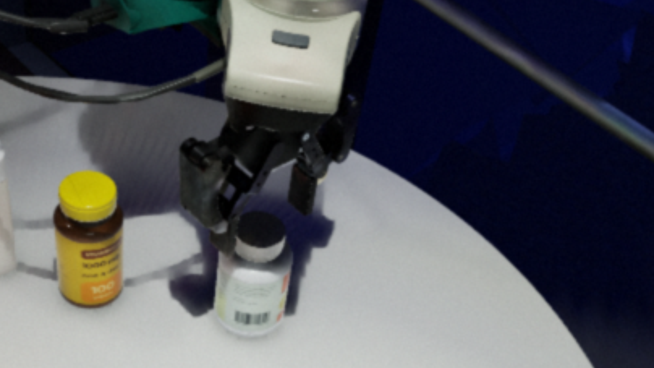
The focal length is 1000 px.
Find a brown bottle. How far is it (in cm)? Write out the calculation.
Position in the image: (84, 243)
Edges: (57, 256), (123, 256)
Span in pixels = 123 − 57 = 66 px
Actual span ≈ 4.7 cm
Depth = focal length × actual span ÷ span in pixels = 1000 × 4.7 ÷ 66 = 71.2 cm
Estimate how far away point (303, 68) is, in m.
0.548
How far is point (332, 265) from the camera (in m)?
0.864
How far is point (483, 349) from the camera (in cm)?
83.0
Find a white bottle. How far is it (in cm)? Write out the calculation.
Position in the image: (264, 294)
Edges: (217, 284), (286, 290)
Span in pixels = √((286 − 217)² + (290 − 284)²) = 69 px
Actual span ≈ 5.3 cm
Depth = focal length × actual span ÷ span in pixels = 1000 × 5.3 ÷ 69 = 76.8 cm
